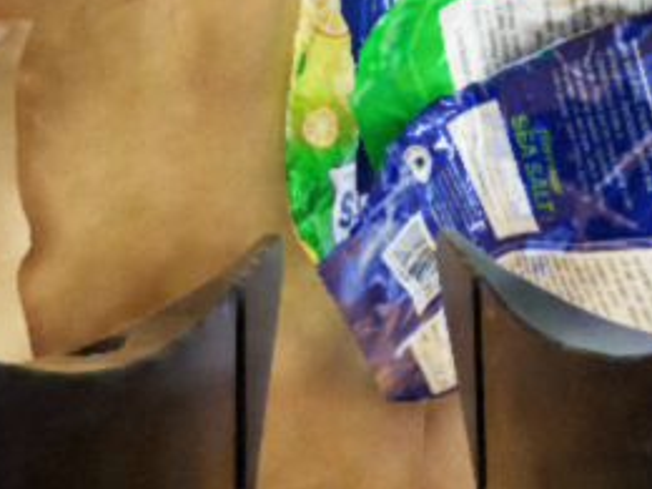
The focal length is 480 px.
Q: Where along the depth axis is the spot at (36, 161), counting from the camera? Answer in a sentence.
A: The camera is 9.3cm from the spot at (36, 161).
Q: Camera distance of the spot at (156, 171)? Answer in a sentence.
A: I'd say 12.6cm.
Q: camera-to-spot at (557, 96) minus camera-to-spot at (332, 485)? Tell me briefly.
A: Something like -3.0cm.
